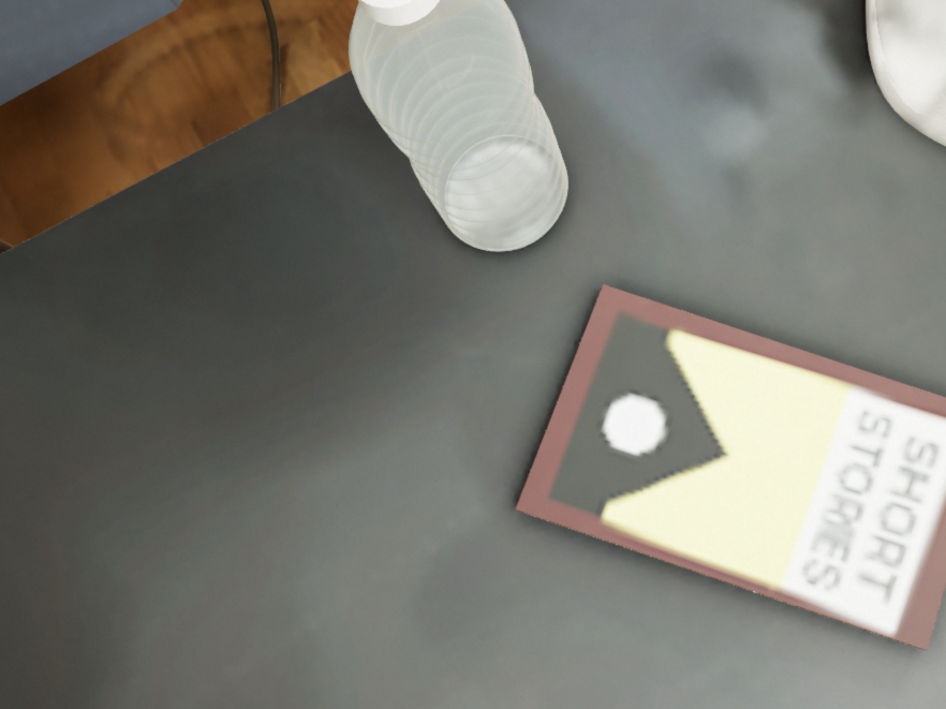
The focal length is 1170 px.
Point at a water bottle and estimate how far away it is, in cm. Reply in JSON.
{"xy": [500, 175], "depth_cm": 47.5}
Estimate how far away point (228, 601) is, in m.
0.547
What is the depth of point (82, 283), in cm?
59.8
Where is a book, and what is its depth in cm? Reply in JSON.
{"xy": [647, 387], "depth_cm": 51.5}
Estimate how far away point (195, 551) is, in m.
0.556
